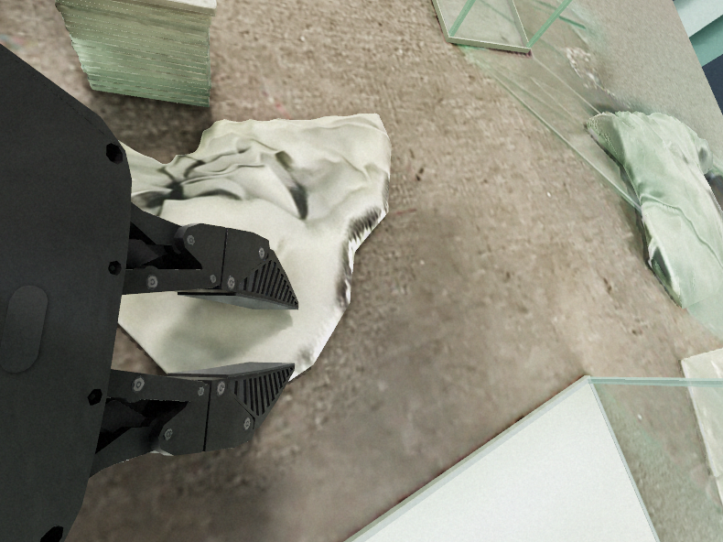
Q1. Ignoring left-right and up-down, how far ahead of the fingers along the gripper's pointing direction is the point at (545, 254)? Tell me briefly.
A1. About 16.5 centimetres, forward only.

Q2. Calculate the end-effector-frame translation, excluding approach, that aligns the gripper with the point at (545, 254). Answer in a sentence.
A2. Slide 21.2 centimetres to the right and 8.6 centimetres up.

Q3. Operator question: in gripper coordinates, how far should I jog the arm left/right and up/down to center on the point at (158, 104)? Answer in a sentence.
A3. In the gripper frame, pointing the fingers straight at the point at (158, 104) calls for a shift of 9.7 centimetres to the left and 15.9 centimetres up.

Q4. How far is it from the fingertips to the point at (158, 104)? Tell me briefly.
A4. 18.6 centimetres away.

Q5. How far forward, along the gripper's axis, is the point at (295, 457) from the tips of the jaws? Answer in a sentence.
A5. It's 3.9 centimetres.

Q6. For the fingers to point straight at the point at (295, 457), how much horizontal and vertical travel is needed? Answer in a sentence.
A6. The offset is 0.1 centimetres to the right and 7.8 centimetres down.

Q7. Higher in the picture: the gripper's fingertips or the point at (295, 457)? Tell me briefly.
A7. The gripper's fingertips are higher in the picture.

